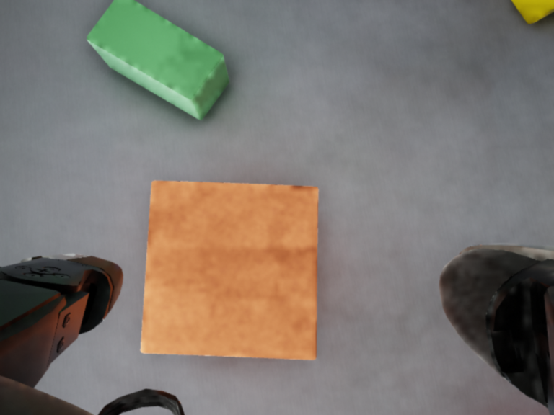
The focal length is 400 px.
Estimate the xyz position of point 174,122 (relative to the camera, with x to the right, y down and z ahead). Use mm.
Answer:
(-53, -44, 205)

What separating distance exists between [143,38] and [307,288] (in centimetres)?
13.6

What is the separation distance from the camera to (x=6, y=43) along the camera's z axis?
210 millimetres

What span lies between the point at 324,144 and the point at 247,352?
11.4cm

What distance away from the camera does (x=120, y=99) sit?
206mm

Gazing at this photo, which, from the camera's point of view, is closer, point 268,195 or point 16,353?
point 16,353

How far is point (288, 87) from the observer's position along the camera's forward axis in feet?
0.682

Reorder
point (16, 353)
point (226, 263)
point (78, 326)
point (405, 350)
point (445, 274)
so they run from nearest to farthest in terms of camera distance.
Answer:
point (16, 353)
point (78, 326)
point (445, 274)
point (226, 263)
point (405, 350)

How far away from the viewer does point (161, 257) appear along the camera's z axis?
5.37 inches

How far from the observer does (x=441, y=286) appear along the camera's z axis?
0.109m

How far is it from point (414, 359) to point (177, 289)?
0.402 ft

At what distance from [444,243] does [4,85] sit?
0.790 ft

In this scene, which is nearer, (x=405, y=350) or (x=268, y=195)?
(x=268, y=195)

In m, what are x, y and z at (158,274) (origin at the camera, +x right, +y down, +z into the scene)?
(-0.041, 0.023, 0.136)

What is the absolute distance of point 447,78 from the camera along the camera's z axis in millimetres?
209

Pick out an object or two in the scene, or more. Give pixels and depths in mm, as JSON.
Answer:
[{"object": "orange cube block", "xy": [252, 303], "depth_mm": 135}, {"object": "green rectangular block", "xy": [191, 85], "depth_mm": 179}]

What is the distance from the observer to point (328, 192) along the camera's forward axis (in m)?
0.201

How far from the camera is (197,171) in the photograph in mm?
202
